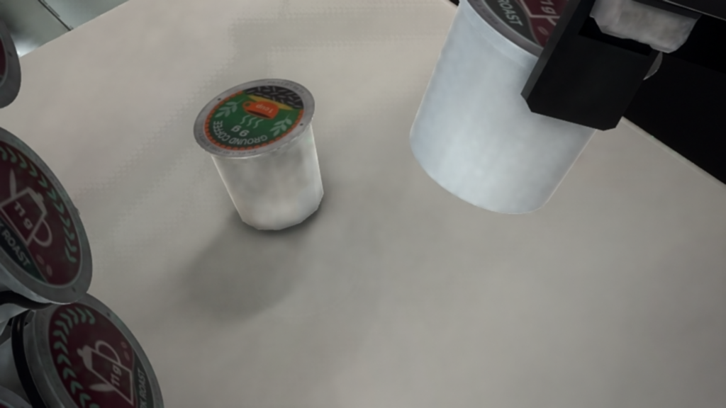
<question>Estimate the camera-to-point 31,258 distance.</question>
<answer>413 mm</answer>
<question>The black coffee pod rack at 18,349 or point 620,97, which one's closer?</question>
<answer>point 620,97</answer>
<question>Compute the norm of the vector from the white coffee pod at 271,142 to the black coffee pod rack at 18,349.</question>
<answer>255 mm</answer>
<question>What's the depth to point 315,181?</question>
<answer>711 mm</answer>
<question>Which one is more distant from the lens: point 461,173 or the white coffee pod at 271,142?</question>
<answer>the white coffee pod at 271,142</answer>
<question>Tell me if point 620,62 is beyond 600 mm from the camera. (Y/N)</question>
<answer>N</answer>
